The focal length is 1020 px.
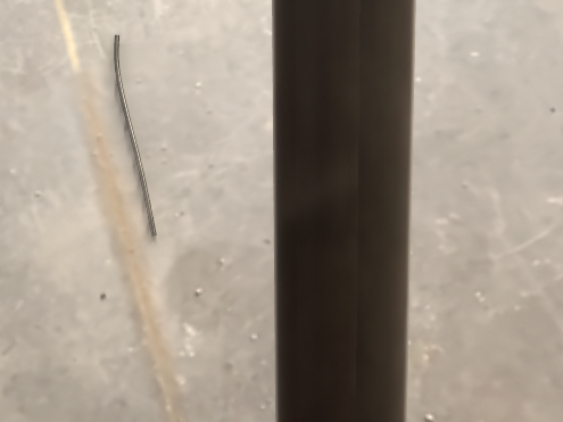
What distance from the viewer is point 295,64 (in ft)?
0.424

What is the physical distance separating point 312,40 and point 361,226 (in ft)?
0.081

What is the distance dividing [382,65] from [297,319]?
3.6 centimetres

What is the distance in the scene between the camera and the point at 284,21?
13.0 cm

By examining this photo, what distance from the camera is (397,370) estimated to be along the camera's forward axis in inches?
5.52

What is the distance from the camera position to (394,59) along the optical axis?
129 mm

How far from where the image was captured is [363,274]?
0.133 m

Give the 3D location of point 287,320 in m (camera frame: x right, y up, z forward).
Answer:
(0.001, -0.015, 0.139)

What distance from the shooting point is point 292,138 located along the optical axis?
0.132m

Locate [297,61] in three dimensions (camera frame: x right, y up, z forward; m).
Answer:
(0.002, 0.019, 0.129)

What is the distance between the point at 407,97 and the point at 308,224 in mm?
21

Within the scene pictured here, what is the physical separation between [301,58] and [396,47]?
12 millimetres

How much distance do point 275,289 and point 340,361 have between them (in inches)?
0.56

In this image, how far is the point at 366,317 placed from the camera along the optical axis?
0.443 feet

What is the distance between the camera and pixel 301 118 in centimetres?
13.0

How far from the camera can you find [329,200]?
0.131m

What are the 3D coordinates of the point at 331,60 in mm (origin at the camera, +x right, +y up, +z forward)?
(6, 19, 127)
